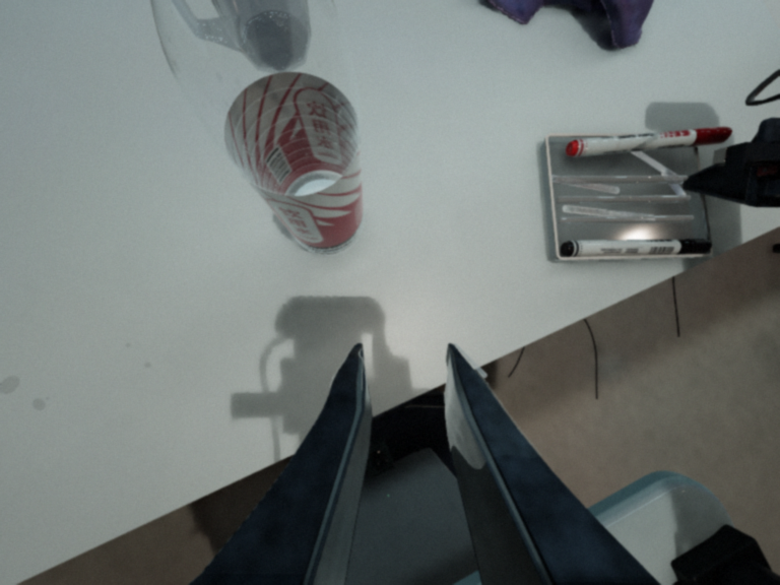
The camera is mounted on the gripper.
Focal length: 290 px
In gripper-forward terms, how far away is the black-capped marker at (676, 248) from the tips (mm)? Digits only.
169
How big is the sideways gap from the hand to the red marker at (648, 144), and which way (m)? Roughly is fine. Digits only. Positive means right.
0.23
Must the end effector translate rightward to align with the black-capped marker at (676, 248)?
yes
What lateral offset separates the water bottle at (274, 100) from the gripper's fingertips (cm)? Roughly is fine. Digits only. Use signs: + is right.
-4
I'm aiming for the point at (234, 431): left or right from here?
left
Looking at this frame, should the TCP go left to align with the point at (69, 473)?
yes
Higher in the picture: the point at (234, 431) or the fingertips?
the fingertips
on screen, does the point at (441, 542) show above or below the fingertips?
below
